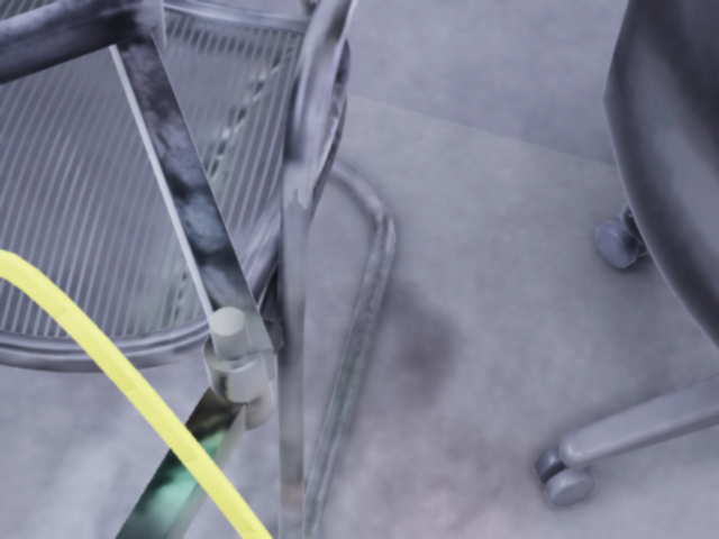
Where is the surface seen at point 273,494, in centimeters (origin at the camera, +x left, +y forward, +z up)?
(9.8, 222.8, -25.8)

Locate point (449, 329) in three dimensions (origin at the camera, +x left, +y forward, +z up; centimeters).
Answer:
(-11.0, 237.1, -7.3)

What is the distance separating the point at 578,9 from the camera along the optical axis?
8.837ft

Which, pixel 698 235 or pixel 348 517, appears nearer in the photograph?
pixel 698 235

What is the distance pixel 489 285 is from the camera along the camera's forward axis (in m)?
2.412

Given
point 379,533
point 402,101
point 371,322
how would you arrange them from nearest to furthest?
point 379,533 → point 371,322 → point 402,101

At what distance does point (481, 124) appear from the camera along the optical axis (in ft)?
8.417

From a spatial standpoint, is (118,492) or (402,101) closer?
(118,492)

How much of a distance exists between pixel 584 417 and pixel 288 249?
0.651 meters

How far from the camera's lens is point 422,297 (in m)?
2.398

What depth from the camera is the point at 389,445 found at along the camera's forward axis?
89.46 inches

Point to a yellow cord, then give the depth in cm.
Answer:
(91, 341), 74.4 cm

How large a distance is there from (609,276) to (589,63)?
35.6 cm

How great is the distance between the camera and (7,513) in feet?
7.220

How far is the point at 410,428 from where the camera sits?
2287 mm

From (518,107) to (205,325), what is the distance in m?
0.895

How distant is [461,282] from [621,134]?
54.8 centimetres

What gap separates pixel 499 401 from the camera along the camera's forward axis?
2.313 metres
